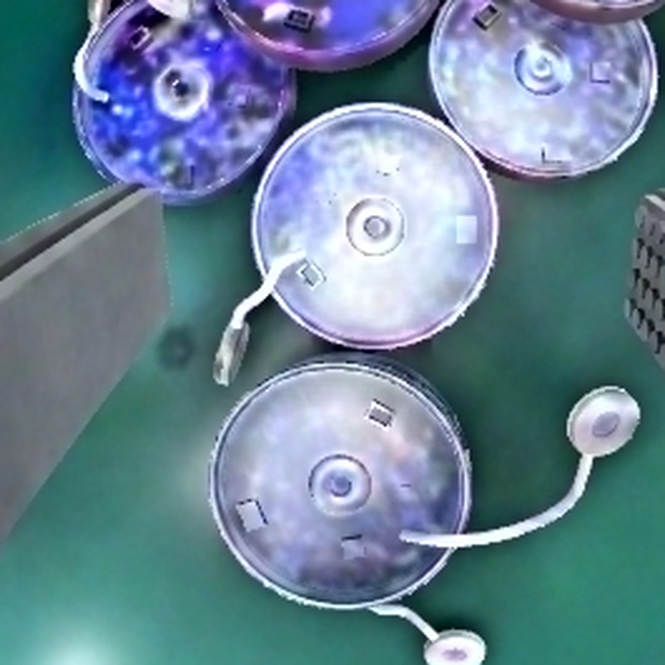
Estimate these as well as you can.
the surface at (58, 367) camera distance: 0.069 m
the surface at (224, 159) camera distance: 0.170 m
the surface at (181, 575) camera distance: 0.189 m
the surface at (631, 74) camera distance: 0.157 m
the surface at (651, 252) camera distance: 0.086 m
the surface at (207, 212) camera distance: 0.178 m
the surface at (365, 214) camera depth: 0.166 m
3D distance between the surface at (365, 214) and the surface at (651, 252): 0.090 m
